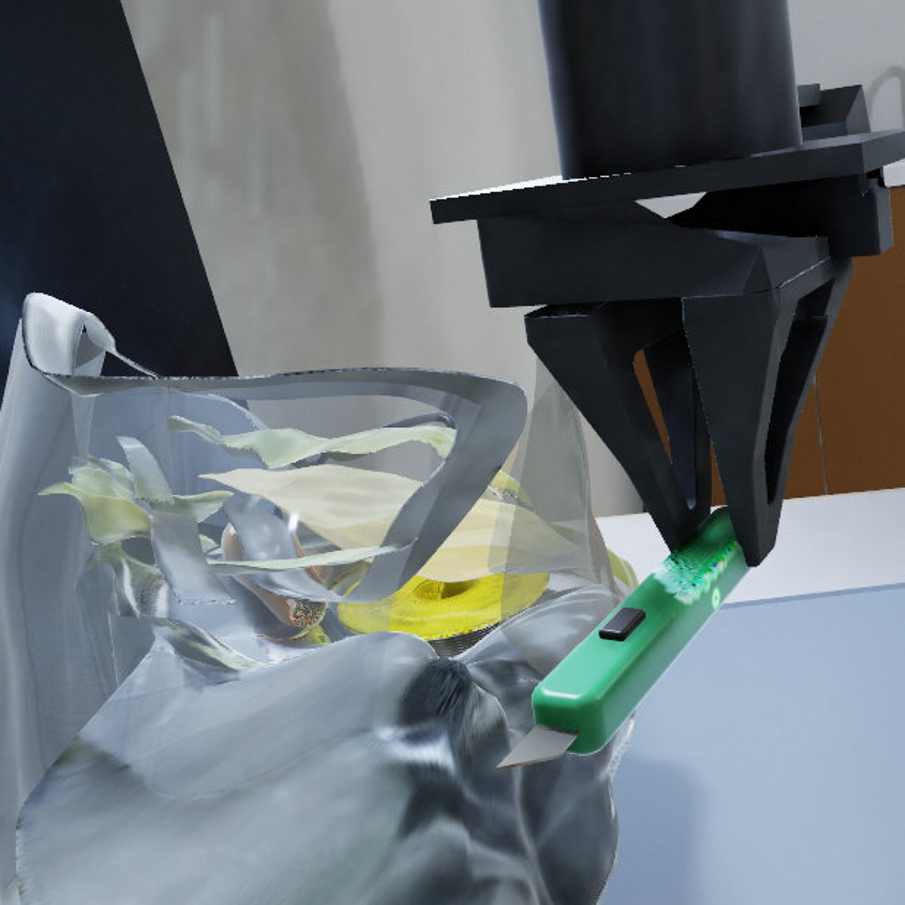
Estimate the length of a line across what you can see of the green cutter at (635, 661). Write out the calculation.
Physical span ≈ 1.7 cm
Endpoints: (598, 625), (657, 683)
Span in the image = √((657 − 598)² + (683 − 625)²) = 83 px
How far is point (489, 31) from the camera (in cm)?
168.9
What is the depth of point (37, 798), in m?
0.259
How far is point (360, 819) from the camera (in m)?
0.240
